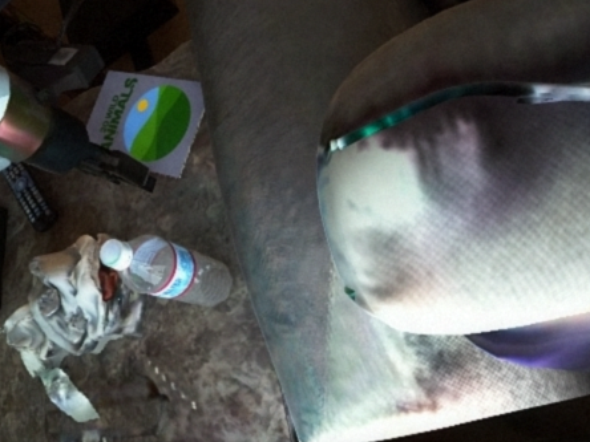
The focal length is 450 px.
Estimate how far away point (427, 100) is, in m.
0.228
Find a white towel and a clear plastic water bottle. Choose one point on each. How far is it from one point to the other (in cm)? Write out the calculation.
White towel: pixel (96, 321), depth: about 63.1 cm
Clear plastic water bottle: pixel (192, 284), depth: about 51.6 cm
Offset across the image: about 16.6 cm
Depth offset = 63.1 - 51.6 = 11.5 cm
Distance = sqrt(offset across the image^2 + depth offset^2) = sqrt(16.6^2 + 11.5^2) = 20.2 cm
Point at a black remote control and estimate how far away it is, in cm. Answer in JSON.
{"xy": [33, 194], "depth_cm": 75.1}
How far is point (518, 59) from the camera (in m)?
0.230
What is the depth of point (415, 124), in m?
0.230
